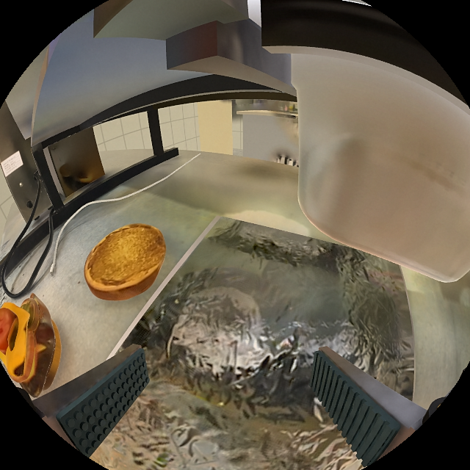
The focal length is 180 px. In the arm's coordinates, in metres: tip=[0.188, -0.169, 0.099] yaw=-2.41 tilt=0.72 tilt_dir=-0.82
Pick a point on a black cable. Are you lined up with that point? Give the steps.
Black cable: pixel (51, 239)
Going straight down, the gripper lands at: (232, 374)
Gap right in the image: about -0.353 m
Gap up in the image: about 0.147 m
Image right, in the arm's axes = (cos(yaw), sin(yaw)) = (cos(-2.41), sin(-2.41)) = (-0.744, -0.668)
Image up, in the arm's axes = (-sin(yaw), cos(yaw)) = (0.668, -0.744)
Move = gap right * image right + gap up * image up = -0.353 * (-0.744, -0.668) + 0.147 * (0.668, -0.744) = (0.361, 0.126) m
Goal = tip + move = (0.188, -0.169) + (0.361, 0.126) = (0.549, -0.043) m
Length of the move = sqrt(0.361^2 + 0.126^2) = 0.382 m
Lined up (within 0.02 m)? 0.382 >= 0.02, so no
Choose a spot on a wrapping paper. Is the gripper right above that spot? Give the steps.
Wrapping paper: pixel (196, 244)
Going straight down, the gripper lands at: (232, 374)
Gap right in the image: about -0.051 m
Gap up in the image: about 0.162 m
Image right, in the arm's axes = (cos(yaw), sin(yaw)) = (cos(-2.41), sin(-2.41)) = (-0.744, -0.668)
Image up, in the arm's axes = (-sin(yaw), cos(yaw)) = (0.668, -0.744)
Move = gap right * image right + gap up * image up = -0.051 * (-0.744, -0.668) + 0.162 * (0.668, -0.744) = (0.146, -0.086) m
Goal = tip + move = (0.188, -0.169) + (0.146, -0.086) = (0.334, -0.255) m
Length of the move = sqrt(0.146^2 + (-0.086)^2) = 0.169 m
Lined up (within 0.02 m)? 0.169 >= 0.02, so no
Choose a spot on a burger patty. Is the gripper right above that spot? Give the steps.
Burger patty: pixel (42, 313)
Going straight down, the gripper lands at: (232, 374)
Gap right in the image: about -0.214 m
Gap up in the image: about 0.008 m
Image right, in the arm's axes = (cos(yaw), sin(yaw)) = (cos(-2.41), sin(-2.41)) = (-0.744, -0.668)
Image up, in the arm's axes = (-sin(yaw), cos(yaw)) = (0.668, -0.744)
Move = gap right * image right + gap up * image up = -0.214 * (-0.744, -0.668) + 0.008 * (0.668, -0.744) = (0.165, 0.137) m
Goal = tip + move = (0.188, -0.169) + (0.165, 0.137) = (0.353, -0.032) m
Length of the move = sqrt(0.165^2 + 0.137^2) = 0.214 m
Lined up (within 0.02 m)? 0.214 >= 0.02, so no
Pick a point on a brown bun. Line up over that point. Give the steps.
Brown bun: pixel (140, 252)
Going straight down, the gripper lands at: (232, 374)
Gap right in the image: about -0.117 m
Gap up in the image: about 0.127 m
Image right, in the arm's axes = (cos(yaw), sin(yaw)) = (cos(-2.41), sin(-2.41)) = (-0.744, -0.668)
Image up, in the arm's axes = (-sin(yaw), cos(yaw)) = (0.668, -0.744)
Move = gap right * image right + gap up * image up = -0.117 * (-0.744, -0.668) + 0.127 * (0.668, -0.744) = (0.172, -0.016) m
Goal = tip + move = (0.188, -0.169) + (0.172, -0.016) = (0.360, -0.185) m
Length of the move = sqrt(0.172^2 + (-0.016)^2) = 0.173 m
Lined up before moving (within 0.02 m)? 0.173 >= 0.02, so no
